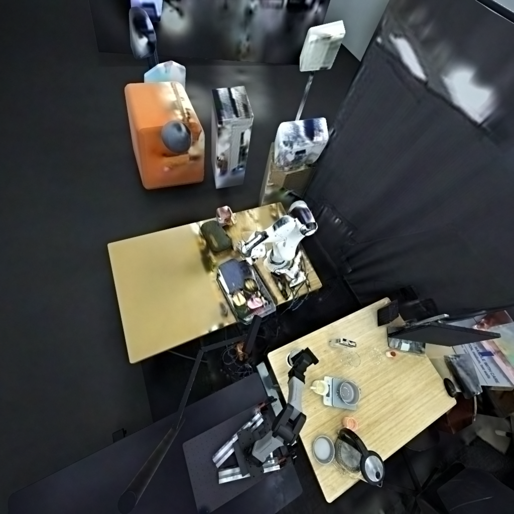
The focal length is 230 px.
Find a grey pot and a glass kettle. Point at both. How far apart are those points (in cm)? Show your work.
Grey pot: at (352, 392), depth ≈ 135.1 cm
Glass kettle: at (346, 454), depth ≈ 113.5 cm
Difference in the image plane ≈ 21.7 cm
Depth difference = 135.1 - 113.5 = 21.6 cm
Total distance = √(difference in the image plane² + depth difference²) = √(21.7² + 21.6²) = 30.6 cm
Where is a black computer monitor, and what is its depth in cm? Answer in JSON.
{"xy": [415, 331], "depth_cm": 125.8}
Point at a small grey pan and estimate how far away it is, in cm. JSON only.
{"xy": [322, 450], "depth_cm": 122.5}
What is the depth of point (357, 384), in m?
1.405
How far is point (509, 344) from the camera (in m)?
1.380
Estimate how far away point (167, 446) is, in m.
0.735
